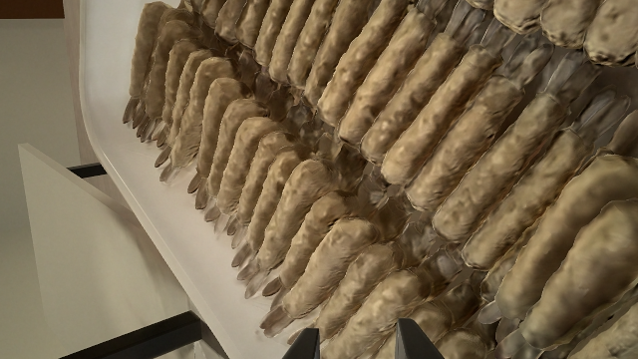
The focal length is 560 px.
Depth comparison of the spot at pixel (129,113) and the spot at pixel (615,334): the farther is the spot at pixel (129,113).
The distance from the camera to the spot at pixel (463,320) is 25.1 centimetres.
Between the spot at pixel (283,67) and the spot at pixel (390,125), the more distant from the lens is the spot at pixel (283,67).
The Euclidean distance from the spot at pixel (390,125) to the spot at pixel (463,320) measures 9.3 centimetres.
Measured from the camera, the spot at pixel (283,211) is 28.7 centimetres away.
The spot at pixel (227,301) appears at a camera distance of 31.7 centimetres.
